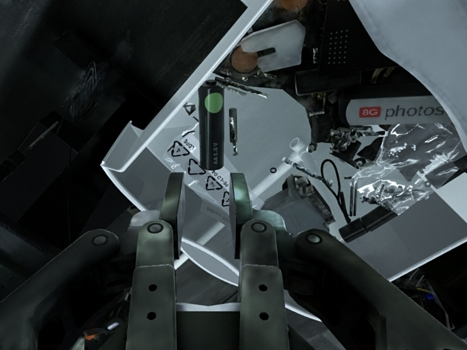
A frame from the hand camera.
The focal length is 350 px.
**For the fingers to point straight at the battery near (211,136), how much horizontal and vertical travel is needed? Use inches. Reply in plain English.**
Roughly 0.1 inches to the right and 0.6 inches up.

**How much left-right adjustment before the fingers are lined up with the twist tie near (339,195)? Use inches. Reply in plain English.**
Looks like 3.1 inches to the right.

**Fingertips: closer than 2 inches to the spot at (341,24)? Return a boolean.**
False

